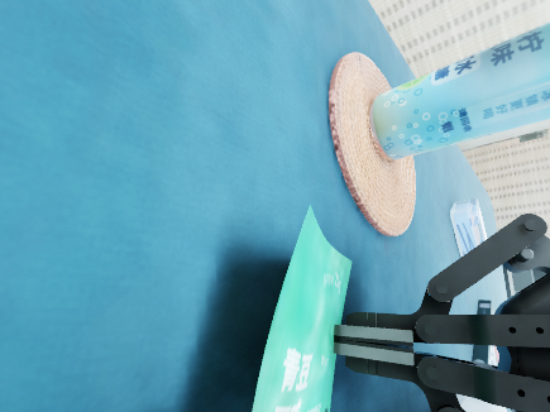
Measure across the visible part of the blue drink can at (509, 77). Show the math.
Physical size ≈ 5.5 cm
Opposite edges: (497, 44), (526, 125)
Size in pixels = √((526 - 497)² + (125 - 44)²) = 86 px
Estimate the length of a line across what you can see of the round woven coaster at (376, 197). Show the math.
Physical size ≈ 14.8 cm
Opposite edges: (342, 57), (400, 234)
Size in pixels = √((400 - 342)² + (234 - 57)²) = 186 px
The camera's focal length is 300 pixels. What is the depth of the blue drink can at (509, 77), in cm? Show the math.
Distance = focal length · physical size / size in pixels = 300 · 5.5 / 86 = 19.2 cm
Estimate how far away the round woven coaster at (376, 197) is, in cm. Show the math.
Distance = focal length · physical size / size in pixels = 300 · 14.8 / 186 = 23.9 cm
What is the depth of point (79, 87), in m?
0.09
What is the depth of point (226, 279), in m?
0.12
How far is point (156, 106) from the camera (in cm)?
11.0
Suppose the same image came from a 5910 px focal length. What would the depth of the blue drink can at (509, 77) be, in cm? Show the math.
Distance = focal length · physical size / size in pixels = 5910 · 5.5 / 86 = 378.0 cm
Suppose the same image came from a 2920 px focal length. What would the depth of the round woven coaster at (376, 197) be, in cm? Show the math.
Distance = focal length · physical size / size in pixels = 2920 · 14.8 / 186 = 232.3 cm
